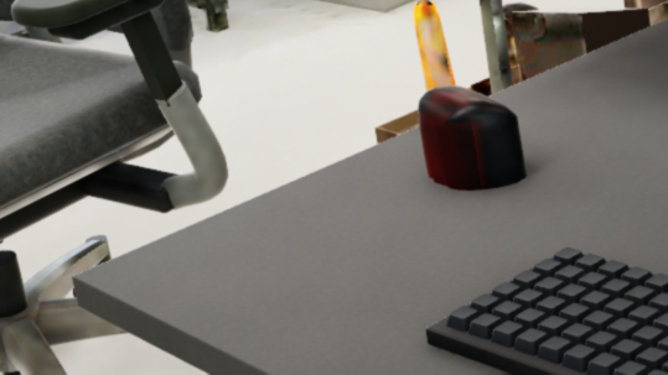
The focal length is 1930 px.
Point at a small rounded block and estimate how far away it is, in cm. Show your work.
Location: (466, 136)
Opposite edges: (462, 86), (480, 190)
Span in pixels = √((480 - 462)² + (190 - 86)²) = 106 px
Real span ≈ 7.7 cm
Depth = focal length × real span / span in pixels = 1930 × 7.7 / 106 = 140.2 cm
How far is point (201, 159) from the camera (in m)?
2.231
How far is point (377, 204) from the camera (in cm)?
140.7
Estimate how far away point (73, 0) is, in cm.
205.1
